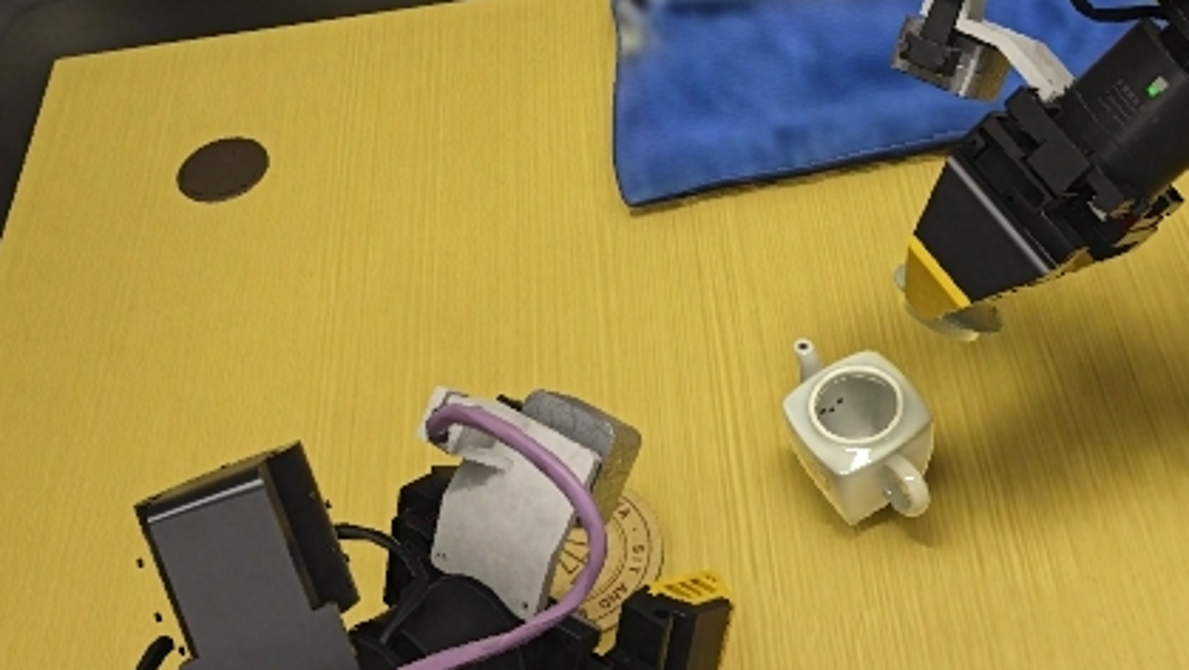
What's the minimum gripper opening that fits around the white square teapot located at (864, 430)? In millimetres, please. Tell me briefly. Probably around 73 mm.
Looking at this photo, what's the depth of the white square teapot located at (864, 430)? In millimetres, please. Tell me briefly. Estimated at 818 mm.
